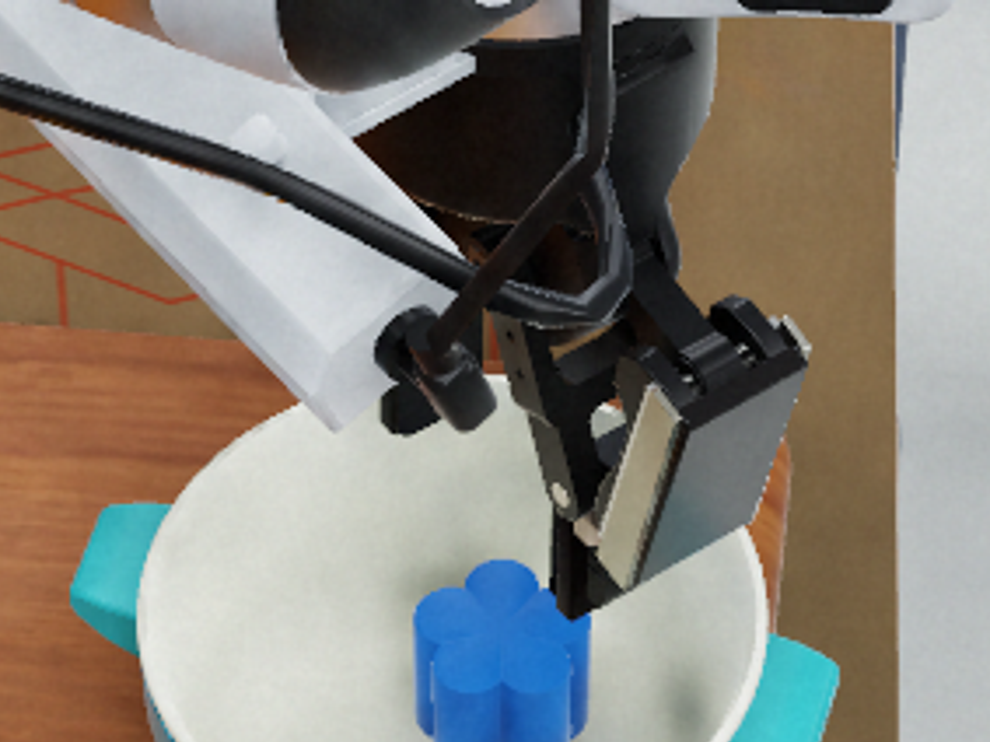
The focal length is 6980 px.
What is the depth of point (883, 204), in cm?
153.9
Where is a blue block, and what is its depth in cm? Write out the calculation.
Location: (484, 722)
Opposite edges: (412, 675), (591, 675)
Size in pixels = 591 − 412 = 179 px
Real size ≈ 3.8 cm
Distance from the camera = focal length × real size ÷ size in pixels = 6980 × 3.8 ÷ 179 = 148.2 cm
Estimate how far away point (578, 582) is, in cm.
143.2
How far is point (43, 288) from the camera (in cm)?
160.5
